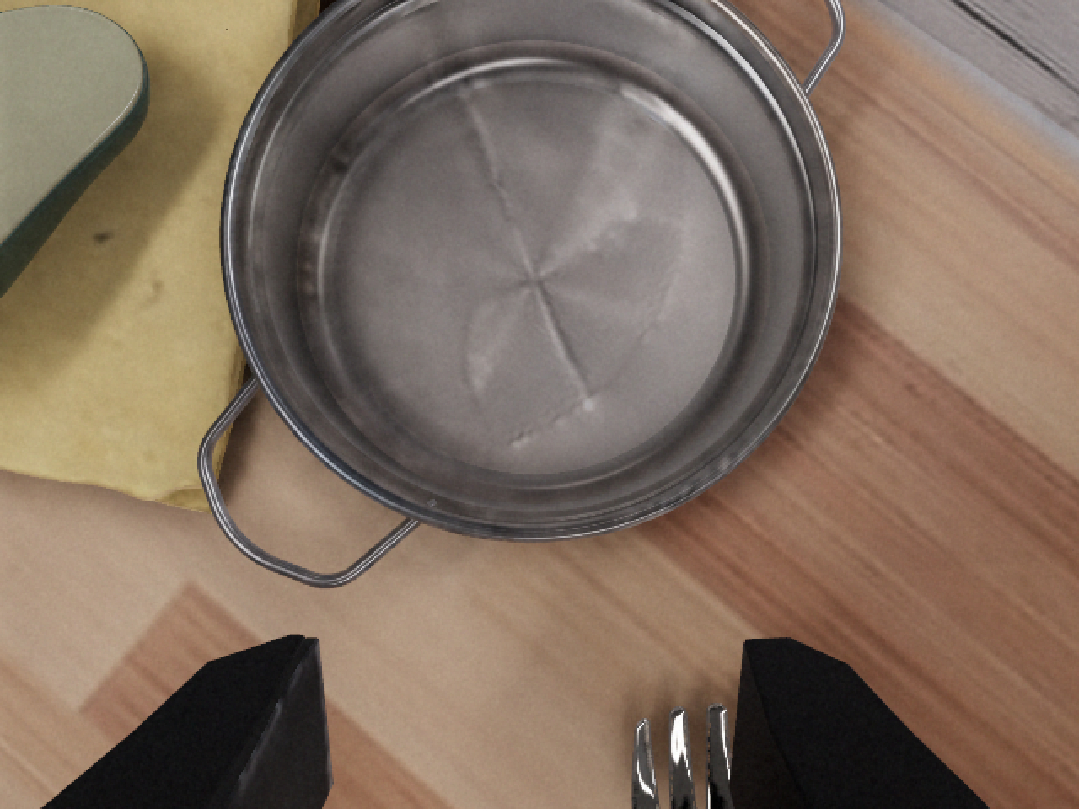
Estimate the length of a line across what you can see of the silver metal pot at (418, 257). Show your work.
True size ~ 9.7 cm
Edge pixels: (224, 294), (837, 294)
Apparent size = 837 - 224 = 613 px
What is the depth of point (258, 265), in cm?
13.7
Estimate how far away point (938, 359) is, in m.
0.160
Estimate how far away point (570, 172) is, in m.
0.162
